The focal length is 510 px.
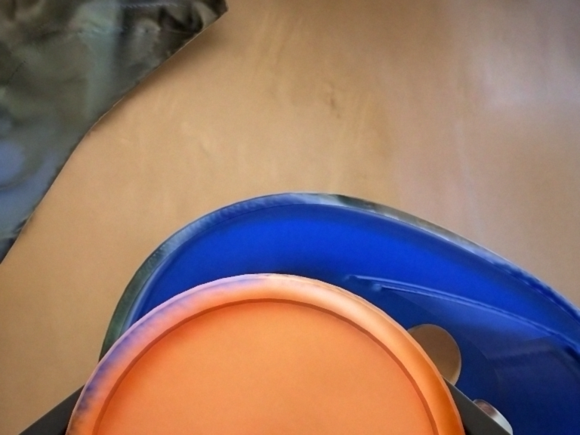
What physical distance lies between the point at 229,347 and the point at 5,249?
309 mm

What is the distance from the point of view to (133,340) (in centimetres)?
7.9

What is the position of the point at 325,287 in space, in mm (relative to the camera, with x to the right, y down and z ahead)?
(6, 11, 83)

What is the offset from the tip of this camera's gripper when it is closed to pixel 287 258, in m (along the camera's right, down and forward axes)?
(0.002, -0.012, 0.197)

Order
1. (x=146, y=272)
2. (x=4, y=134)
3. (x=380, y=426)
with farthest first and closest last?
1. (x=4, y=134)
2. (x=146, y=272)
3. (x=380, y=426)

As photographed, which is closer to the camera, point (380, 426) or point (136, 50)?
point (380, 426)

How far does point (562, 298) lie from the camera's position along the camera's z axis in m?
0.223

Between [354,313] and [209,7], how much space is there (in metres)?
0.327

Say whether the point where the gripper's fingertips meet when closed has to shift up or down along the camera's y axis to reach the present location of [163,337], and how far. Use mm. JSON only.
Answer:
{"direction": "up", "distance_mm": 18}

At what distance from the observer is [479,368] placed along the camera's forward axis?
0.311 meters

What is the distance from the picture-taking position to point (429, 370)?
0.079 meters

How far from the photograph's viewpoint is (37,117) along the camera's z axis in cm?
35.4

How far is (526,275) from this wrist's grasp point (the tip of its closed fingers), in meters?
0.163

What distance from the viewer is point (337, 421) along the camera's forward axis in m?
0.077

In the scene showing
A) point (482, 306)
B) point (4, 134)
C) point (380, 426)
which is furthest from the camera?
point (4, 134)

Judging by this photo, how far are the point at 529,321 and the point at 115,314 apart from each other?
0.637 feet

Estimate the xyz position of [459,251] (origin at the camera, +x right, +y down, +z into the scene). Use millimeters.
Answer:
(78, 15, 233)

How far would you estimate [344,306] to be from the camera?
0.081 meters

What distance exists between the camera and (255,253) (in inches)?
11.11

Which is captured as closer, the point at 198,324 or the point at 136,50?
the point at 198,324

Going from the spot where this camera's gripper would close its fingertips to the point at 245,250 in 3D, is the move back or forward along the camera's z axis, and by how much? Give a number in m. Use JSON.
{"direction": "forward", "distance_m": 0.167}

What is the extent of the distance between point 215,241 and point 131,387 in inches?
6.63

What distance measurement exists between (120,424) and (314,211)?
173 millimetres

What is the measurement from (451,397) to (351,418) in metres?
0.016

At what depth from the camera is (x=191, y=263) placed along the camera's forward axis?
24.8cm

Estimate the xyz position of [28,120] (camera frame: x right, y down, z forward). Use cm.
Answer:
(-18.3, -6.8, 35.3)

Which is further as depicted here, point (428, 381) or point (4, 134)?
point (4, 134)
